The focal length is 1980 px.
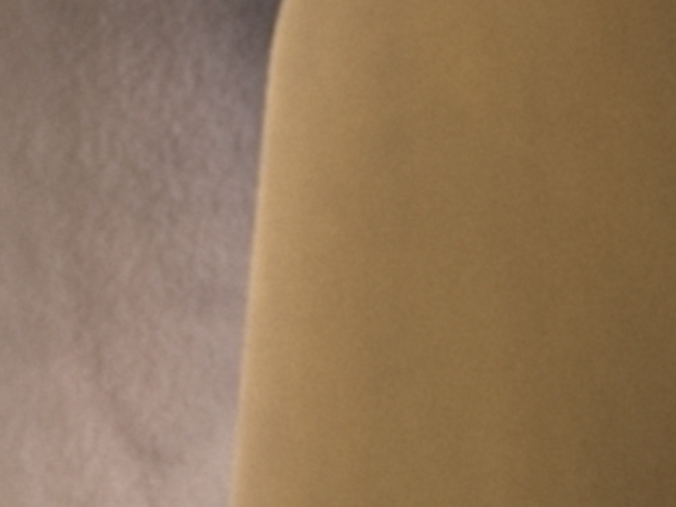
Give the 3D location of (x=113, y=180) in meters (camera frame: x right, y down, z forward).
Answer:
(-0.021, -0.007, 0.184)

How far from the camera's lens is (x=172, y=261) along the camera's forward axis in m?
0.190

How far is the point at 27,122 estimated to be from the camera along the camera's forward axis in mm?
179

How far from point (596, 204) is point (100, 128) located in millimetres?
107

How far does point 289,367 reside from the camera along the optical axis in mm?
97

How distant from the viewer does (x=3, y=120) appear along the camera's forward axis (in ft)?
0.585

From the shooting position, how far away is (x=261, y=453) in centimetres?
9.6

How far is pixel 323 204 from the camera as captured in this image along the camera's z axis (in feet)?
0.341

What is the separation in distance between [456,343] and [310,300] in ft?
0.065

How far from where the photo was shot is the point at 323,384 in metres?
0.090

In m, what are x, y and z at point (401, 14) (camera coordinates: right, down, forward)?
(0.004, -0.013, 0.110)

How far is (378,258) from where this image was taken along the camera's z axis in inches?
3.61

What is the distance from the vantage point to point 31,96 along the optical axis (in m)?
0.178

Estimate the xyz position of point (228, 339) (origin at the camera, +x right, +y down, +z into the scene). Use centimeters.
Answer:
(-1.1, 0.8, 19.6)
